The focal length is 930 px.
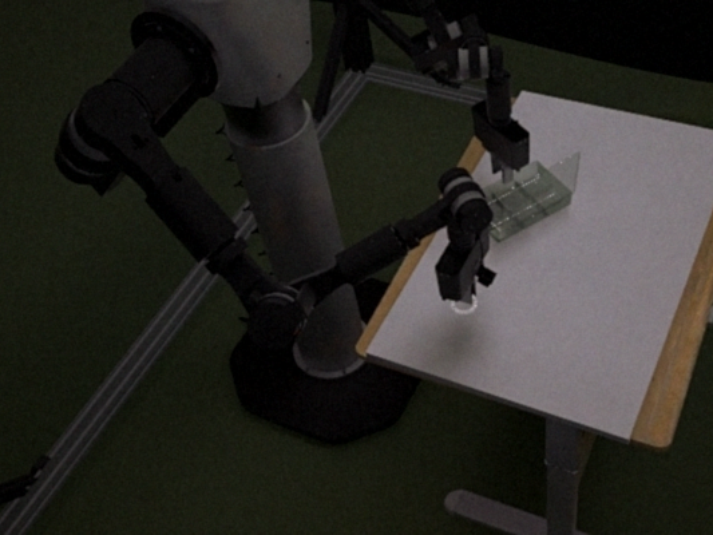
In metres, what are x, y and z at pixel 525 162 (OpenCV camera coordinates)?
(0.330, -0.206, 1.808)

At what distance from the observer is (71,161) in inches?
56.86

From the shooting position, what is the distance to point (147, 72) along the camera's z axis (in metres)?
1.486

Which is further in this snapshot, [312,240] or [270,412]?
[270,412]

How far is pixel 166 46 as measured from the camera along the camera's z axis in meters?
1.520

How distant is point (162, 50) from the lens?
1.514 metres

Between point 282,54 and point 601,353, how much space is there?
2.595ft

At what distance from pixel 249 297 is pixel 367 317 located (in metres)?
1.176

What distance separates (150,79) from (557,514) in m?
1.204

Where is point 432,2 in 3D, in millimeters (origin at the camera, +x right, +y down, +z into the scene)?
(160, -559, 1946)

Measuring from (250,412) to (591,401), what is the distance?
42.07 inches

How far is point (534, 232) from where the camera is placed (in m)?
1.878

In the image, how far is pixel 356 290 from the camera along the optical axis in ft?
8.532

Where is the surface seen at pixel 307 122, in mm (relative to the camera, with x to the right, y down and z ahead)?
(-100, -292, 1869)

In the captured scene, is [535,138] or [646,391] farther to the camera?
[535,138]

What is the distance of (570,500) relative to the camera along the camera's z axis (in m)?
1.874

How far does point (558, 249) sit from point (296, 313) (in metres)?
0.692

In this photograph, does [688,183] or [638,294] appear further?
[688,183]

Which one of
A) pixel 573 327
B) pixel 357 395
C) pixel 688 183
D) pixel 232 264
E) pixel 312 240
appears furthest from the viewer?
pixel 357 395

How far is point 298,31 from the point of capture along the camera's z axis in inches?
67.19

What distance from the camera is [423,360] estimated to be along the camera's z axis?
5.624 feet

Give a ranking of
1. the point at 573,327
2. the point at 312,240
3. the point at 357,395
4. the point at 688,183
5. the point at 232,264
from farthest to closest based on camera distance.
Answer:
the point at 357,395 > the point at 312,240 > the point at 688,183 > the point at 573,327 > the point at 232,264

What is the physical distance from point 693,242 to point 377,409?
0.906 metres
